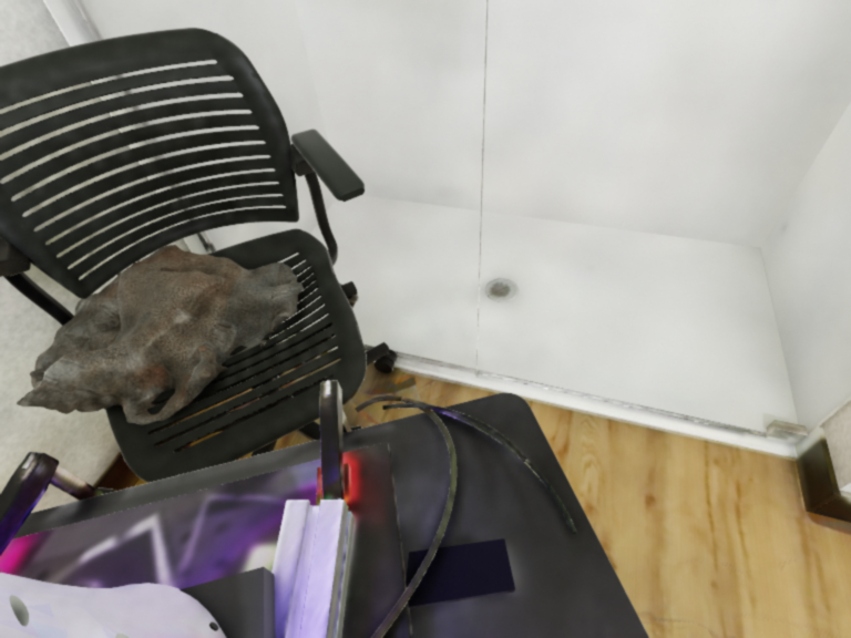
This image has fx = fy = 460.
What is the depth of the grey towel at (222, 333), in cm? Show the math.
True span ~ 36.6 cm
Edge pixels: (125, 415), (293, 274)
Apparent span = sqrt((293 - 125)**2 + (415 - 274)**2) = 219 px
Depth = focal length * true span / apparent span = 460 * 36.6 / 219 = 76.9 cm
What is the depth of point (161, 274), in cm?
80.5
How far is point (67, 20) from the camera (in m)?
0.822
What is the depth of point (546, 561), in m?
0.332
